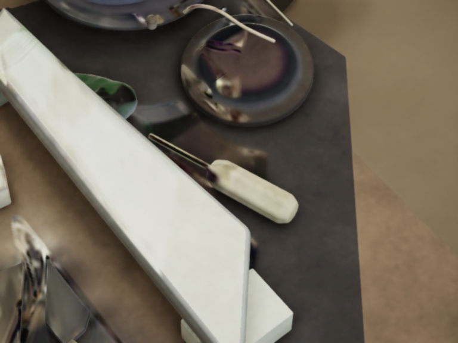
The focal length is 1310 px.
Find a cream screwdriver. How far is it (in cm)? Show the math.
Location: (250, 197)
Edges: (149, 134), (295, 214)
Size in pixels = sqrt((295 - 149)**2 + (214 - 134)**2) = 166 px
Real size ~ 14.5 cm
Depth = focal length * real size / size in pixels = 1310 * 14.5 / 166 = 114.4 cm
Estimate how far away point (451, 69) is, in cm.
205.5
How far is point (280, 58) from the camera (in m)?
1.14
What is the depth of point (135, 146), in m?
1.04
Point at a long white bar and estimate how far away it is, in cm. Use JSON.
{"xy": [203, 292], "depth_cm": 98.1}
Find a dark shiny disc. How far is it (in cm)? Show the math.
Location: (226, 77)
Edges: (181, 63), (313, 69)
Size in pixels = sqrt((313 - 181)**2 + (69 - 63)**2) = 132 px
Real size ~ 11.6 cm
Depth = focal length * real size / size in pixels = 1310 * 11.6 / 132 = 115.1 cm
